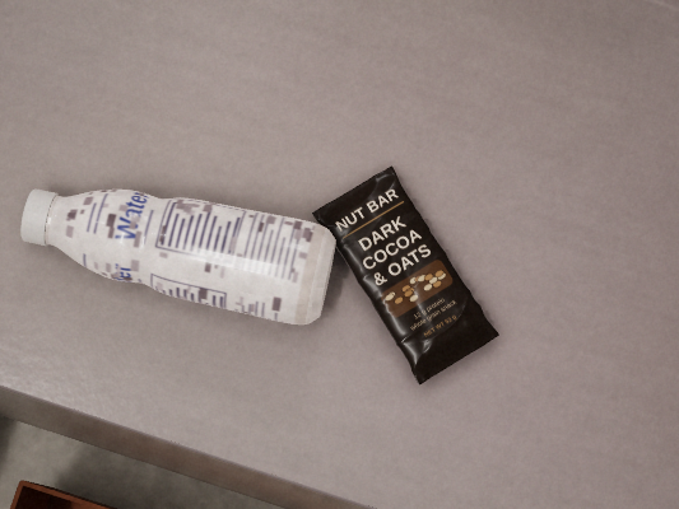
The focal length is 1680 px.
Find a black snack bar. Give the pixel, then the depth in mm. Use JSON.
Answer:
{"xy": [399, 295], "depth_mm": 1093}

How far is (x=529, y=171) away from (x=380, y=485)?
23.3 centimetres

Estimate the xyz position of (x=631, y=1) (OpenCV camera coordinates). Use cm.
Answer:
(20.0, -17.4, 115.3)

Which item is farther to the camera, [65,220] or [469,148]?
[469,148]

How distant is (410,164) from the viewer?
3.685ft

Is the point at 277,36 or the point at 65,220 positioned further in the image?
the point at 277,36

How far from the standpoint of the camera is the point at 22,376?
1082 mm

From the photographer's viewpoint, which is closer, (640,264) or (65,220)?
(65,220)

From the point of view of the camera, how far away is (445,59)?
1.137 m

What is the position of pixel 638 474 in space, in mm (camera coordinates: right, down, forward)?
(196, 144, 1101)

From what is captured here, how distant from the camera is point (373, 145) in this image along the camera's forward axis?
1124mm

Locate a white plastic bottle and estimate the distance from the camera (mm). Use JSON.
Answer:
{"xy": [285, 251], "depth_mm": 1037}

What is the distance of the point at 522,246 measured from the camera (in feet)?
3.674

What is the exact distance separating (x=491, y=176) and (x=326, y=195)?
111 millimetres

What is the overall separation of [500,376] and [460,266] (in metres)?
0.077

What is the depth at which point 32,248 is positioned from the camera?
109.6 centimetres

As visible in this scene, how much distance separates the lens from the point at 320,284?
1.040m

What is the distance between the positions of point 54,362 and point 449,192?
28.3 centimetres

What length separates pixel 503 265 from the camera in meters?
1.117
